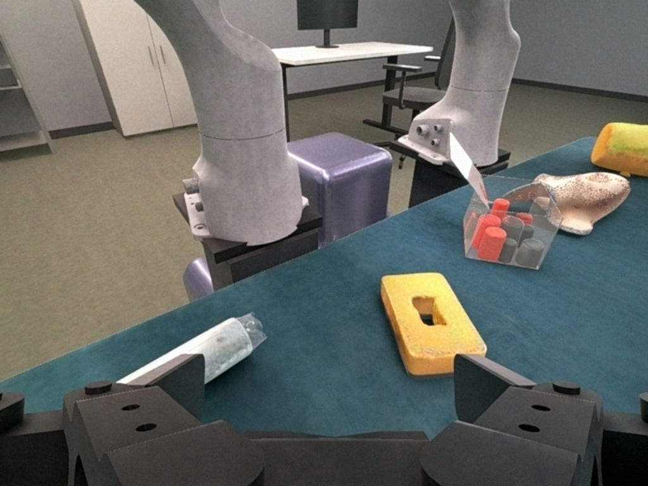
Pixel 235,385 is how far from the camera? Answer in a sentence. The camera's distance to pixel 235,385 comes out to 307 millimetres.
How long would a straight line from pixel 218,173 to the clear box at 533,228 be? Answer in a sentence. As the crow flies, pixel 218,173 to the clear box at 533,228 is 389 millimetres.
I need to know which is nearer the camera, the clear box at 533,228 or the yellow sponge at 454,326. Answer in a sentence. Of the yellow sponge at 454,326 and the clear box at 533,228, the one nearer the lens is the yellow sponge.
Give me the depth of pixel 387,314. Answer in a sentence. The camera is separated from pixel 387,314 by 370 millimetres.
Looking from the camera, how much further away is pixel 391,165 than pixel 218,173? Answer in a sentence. The offset in depth of pixel 391,165 relative to pixel 218,173 is 304 millimetres.
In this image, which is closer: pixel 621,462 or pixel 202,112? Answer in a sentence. Out of pixel 621,462 and pixel 202,112, closest to the camera is pixel 621,462.
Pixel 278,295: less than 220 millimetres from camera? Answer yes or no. No.
